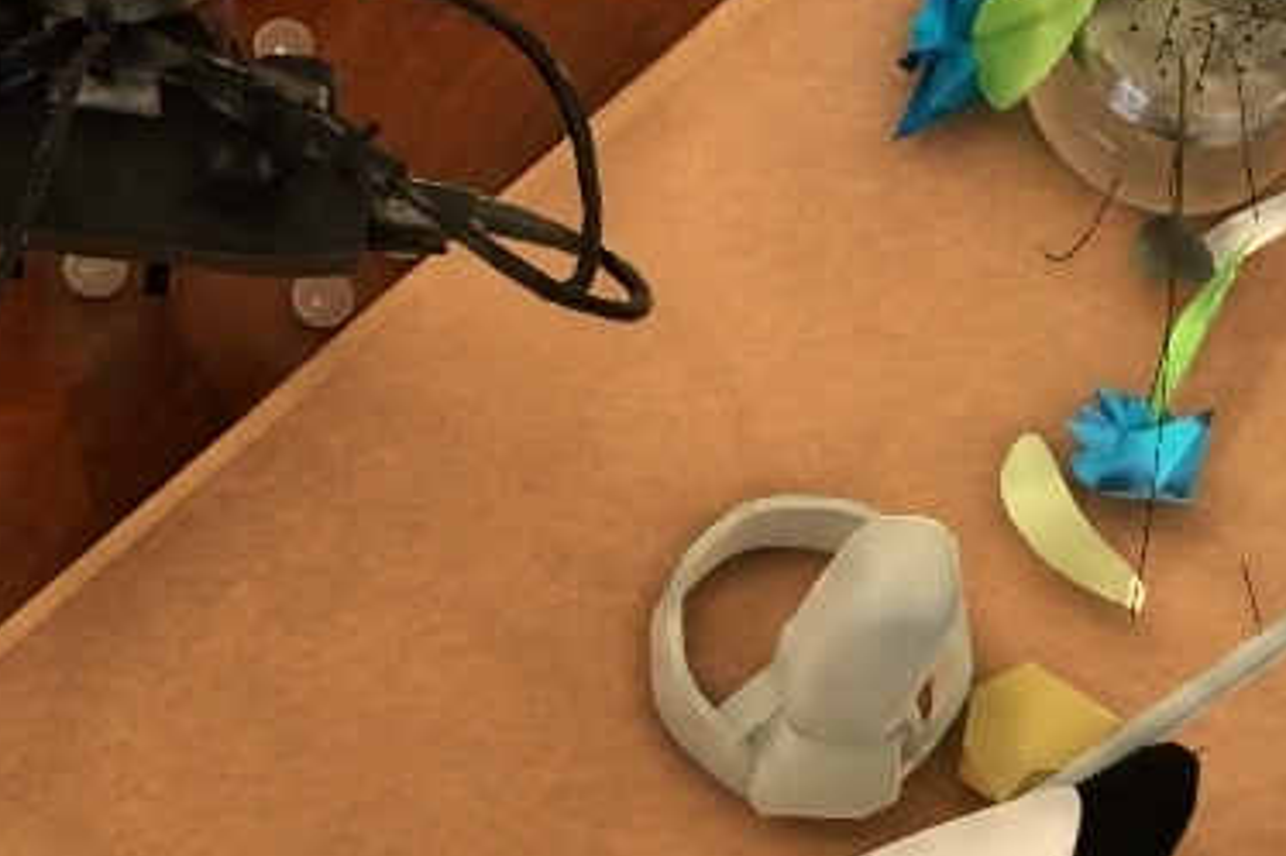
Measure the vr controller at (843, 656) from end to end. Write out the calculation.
Actual size ≈ 9.3 cm
Edge pixels: (650, 656), (973, 656)
Apparent size = 973 - 650 = 323 px
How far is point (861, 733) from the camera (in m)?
0.807
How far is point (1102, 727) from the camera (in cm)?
82.8
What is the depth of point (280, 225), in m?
0.706
